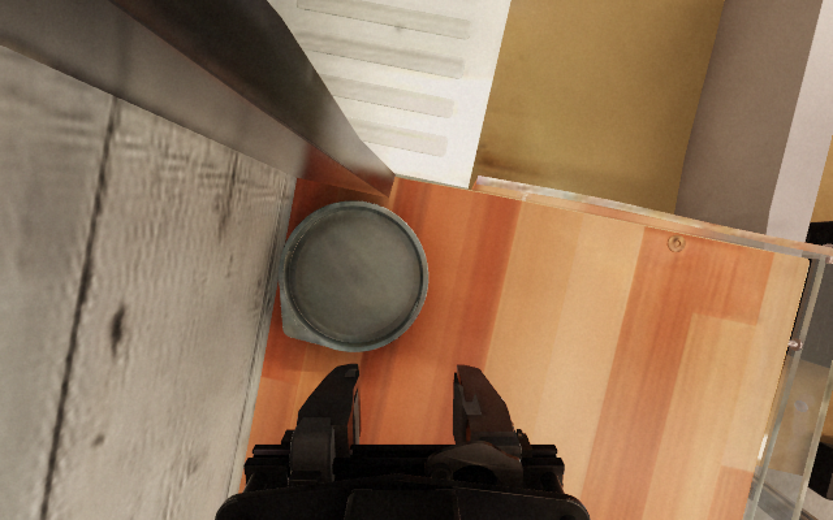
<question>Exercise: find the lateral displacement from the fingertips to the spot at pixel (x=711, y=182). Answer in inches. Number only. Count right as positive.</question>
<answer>7.2</answer>
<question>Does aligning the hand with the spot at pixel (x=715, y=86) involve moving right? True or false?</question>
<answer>True</answer>
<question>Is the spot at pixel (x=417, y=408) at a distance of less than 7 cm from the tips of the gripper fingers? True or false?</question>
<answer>True</answer>
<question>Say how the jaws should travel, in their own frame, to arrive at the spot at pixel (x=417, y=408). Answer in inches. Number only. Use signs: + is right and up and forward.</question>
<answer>0.2, -0.9, 1.1</answer>
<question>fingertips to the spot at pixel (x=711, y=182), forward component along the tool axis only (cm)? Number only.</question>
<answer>10.5</answer>
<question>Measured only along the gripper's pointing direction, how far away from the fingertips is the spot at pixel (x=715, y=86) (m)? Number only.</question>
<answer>0.137</answer>
